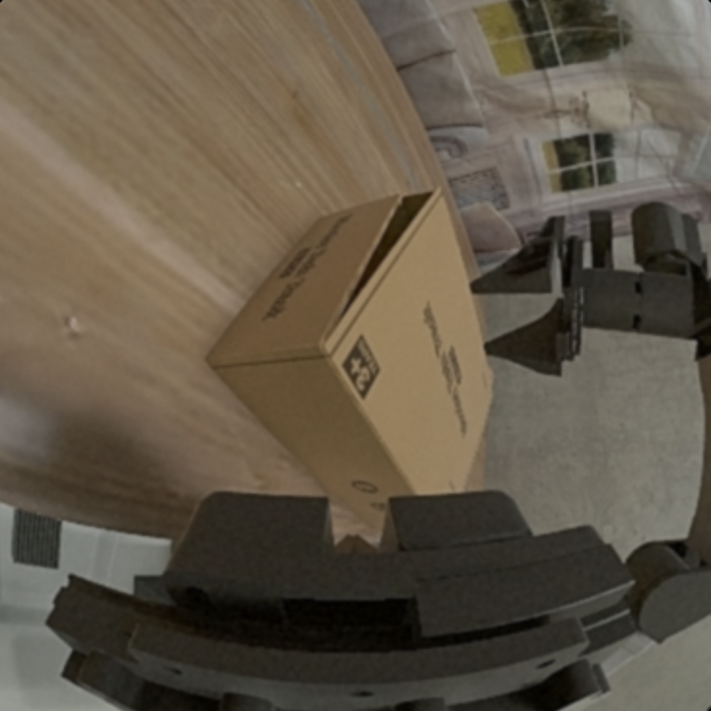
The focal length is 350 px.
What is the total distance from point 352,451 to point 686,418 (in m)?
0.966

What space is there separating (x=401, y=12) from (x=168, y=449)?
0.705 metres

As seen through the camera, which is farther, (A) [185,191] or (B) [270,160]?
(B) [270,160]

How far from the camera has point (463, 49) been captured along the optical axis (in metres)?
0.439

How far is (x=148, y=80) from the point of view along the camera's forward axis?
0.110 meters

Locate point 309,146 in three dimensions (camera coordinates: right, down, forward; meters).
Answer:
(-0.035, -0.160, 0.232)

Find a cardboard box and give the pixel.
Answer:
(338, 368)

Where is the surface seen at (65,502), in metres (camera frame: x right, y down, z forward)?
(-0.098, 0.049, 0.081)

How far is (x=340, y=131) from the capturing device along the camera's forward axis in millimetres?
279

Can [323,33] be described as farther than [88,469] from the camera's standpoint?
Yes

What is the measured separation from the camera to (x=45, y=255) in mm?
82

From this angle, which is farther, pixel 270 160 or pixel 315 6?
pixel 315 6

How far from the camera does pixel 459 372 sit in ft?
0.731

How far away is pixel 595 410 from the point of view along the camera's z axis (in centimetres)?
74.8

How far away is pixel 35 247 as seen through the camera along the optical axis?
0.257 feet

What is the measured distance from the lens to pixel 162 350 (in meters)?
0.126

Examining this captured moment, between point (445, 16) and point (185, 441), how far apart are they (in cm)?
71.0

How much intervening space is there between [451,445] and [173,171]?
0.740ft
